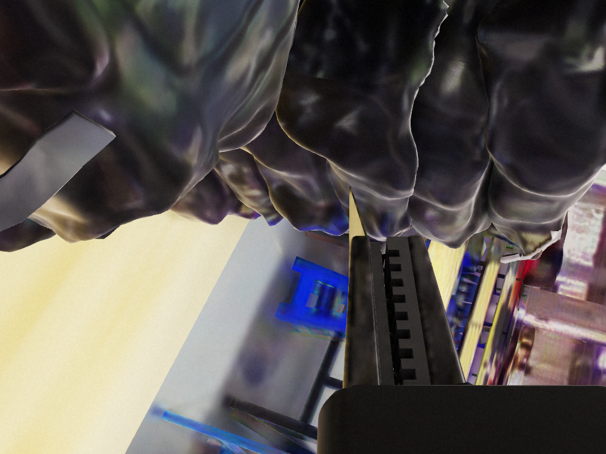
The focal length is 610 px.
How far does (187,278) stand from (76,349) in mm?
268

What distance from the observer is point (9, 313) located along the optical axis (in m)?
0.795

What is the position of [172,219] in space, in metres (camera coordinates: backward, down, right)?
(-1.060, -0.013, -0.224)

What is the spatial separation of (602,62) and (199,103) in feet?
1.527

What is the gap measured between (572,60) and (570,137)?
8.4 cm

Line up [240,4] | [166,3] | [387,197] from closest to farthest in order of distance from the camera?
[166,3] < [240,4] < [387,197]

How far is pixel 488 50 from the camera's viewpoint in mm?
609

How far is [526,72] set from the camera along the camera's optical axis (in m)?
0.624

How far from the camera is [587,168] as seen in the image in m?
0.659

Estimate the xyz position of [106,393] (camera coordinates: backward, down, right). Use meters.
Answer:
(-1.001, 0.268, -0.317)

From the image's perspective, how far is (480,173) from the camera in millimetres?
723

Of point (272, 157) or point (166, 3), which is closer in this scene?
point (166, 3)

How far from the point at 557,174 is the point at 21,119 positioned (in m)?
0.577

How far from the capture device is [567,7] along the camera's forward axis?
23.79 inches

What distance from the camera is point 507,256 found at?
865 mm

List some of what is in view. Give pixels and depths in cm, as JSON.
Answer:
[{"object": "backpack", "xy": [547, 71], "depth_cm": 61.4}]

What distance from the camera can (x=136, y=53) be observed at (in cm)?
25.7

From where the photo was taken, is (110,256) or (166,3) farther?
(110,256)
